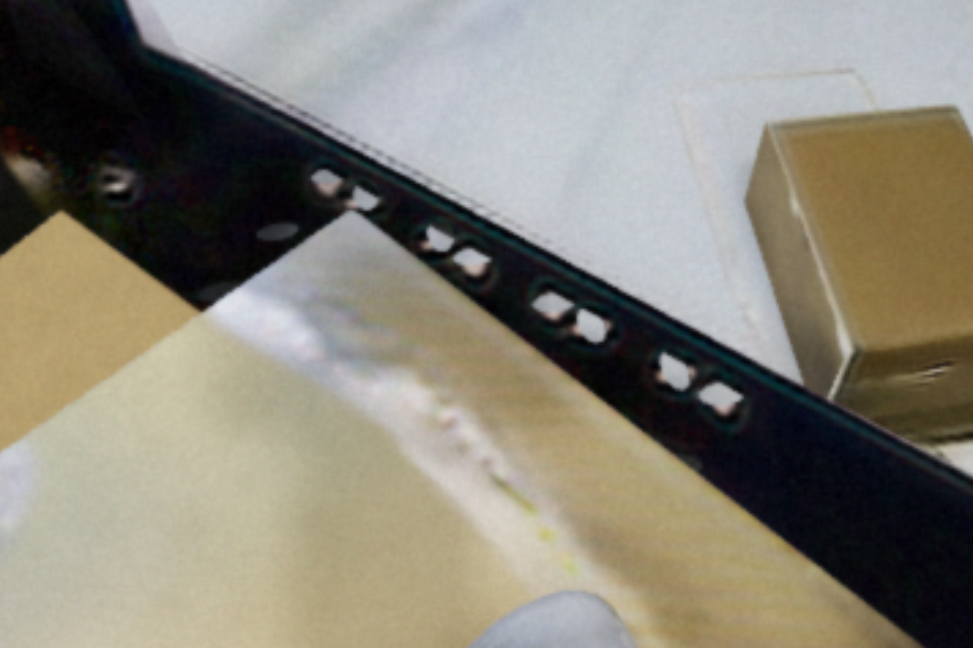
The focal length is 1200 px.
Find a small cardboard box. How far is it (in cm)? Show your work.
Location: (889, 272)
Endpoints: (858, 112), (955, 404)
Span in the image = √((955 − 858)² + (404 − 112)²) = 308 px
Physical span ≈ 16.3 cm
Depth = focal length × physical span ÷ span in the image = 1200 × 16.3 ÷ 308 = 63.5 cm
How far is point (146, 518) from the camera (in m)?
0.137
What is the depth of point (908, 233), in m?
0.607
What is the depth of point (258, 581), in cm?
13.2
